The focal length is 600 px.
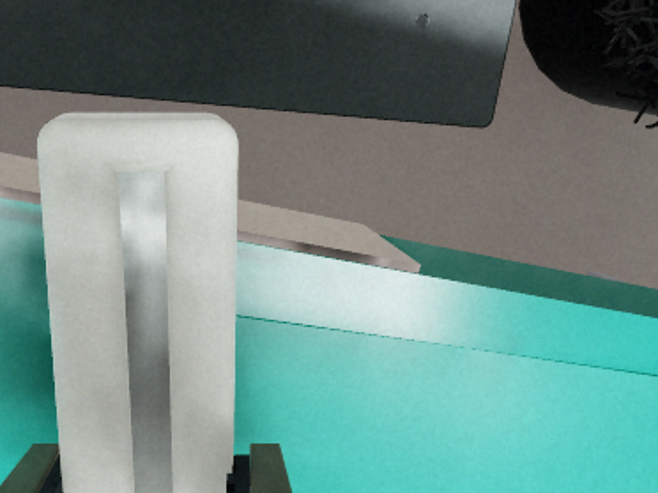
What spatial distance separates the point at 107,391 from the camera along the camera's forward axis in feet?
0.228

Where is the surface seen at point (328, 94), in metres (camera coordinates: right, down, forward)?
(-0.003, -0.140, 0.558)

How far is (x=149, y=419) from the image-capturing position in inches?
3.00

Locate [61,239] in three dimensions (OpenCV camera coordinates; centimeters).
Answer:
(-3.0, -0.1, 6.3)

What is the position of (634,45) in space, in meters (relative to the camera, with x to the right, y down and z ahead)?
(0.315, -0.212, 0.686)

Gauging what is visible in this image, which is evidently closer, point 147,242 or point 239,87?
point 147,242

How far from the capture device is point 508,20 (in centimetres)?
59.0

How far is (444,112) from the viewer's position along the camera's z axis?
597 mm

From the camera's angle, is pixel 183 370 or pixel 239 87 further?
pixel 239 87

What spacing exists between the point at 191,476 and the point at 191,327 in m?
0.021

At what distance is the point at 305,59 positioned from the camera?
0.543m

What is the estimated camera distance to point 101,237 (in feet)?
0.211

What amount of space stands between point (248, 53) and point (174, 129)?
1.616 ft

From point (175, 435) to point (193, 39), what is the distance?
49.0 centimetres

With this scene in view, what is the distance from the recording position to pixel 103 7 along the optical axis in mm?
481

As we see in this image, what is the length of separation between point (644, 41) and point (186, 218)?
725mm

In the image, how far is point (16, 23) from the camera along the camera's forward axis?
464mm

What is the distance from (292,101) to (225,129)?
1.640ft

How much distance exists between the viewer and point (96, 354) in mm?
68

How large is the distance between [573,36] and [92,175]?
0.828 meters

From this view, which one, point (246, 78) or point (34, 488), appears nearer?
point (34, 488)
